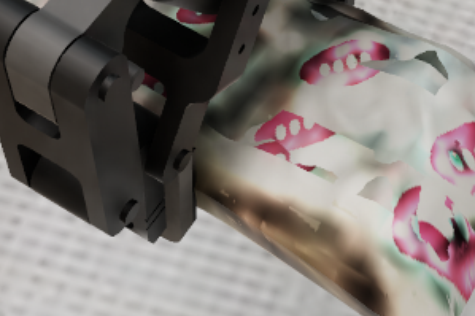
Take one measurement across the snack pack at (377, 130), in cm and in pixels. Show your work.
Actual size ~ 6.2 cm
Opposite edges: (299, 272), (427, 40)
Size in the image = sqrt((427 - 299)**2 + (272 - 40)**2) = 265 px
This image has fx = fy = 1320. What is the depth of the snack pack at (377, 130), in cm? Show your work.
Depth = focal length * actual size / size in the image = 1320 * 6.2 / 265 = 30.9 cm
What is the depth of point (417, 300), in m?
0.284
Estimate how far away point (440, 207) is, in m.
0.289
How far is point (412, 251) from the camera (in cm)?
28.3
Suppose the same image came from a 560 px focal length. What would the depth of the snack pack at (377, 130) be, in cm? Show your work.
Depth = focal length * actual size / size in the image = 560 * 6.2 / 265 = 13.1 cm
